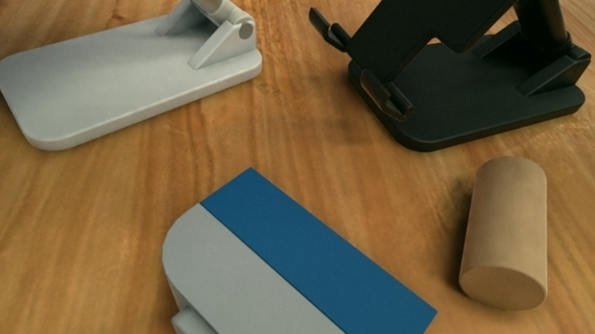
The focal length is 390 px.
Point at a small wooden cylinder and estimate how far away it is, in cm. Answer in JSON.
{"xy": [520, 262], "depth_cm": 11.1}
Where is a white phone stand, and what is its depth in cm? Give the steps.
Location: (131, 81)
Edge pixels: (6, 100), (242, 10)
Size in pixels = sqrt((242 - 6)^2 + (100 - 10)^2) = 253 px
Actual size: about 11.0 cm
Depth = focal length * actual size / size in pixels = 390 * 11.0 / 253 = 17.0 cm
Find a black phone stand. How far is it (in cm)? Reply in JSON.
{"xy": [443, 4], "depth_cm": 14.2}
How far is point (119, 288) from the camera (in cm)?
12.0
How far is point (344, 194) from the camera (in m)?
0.152
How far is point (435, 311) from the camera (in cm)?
9.1
